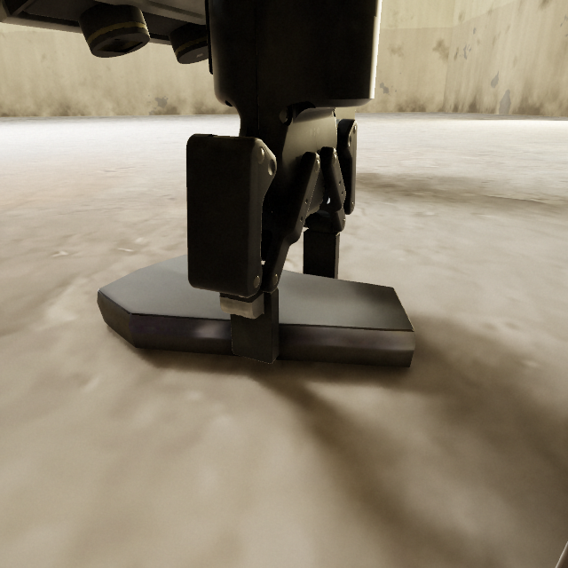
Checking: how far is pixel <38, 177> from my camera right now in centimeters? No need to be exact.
81
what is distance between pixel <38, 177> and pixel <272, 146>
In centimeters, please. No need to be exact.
80
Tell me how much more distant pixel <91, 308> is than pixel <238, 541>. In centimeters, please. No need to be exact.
15
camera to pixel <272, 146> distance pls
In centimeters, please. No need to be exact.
17
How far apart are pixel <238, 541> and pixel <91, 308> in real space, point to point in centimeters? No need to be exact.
20
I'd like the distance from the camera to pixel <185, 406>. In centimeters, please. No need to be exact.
19
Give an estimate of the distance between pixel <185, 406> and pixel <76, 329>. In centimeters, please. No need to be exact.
11
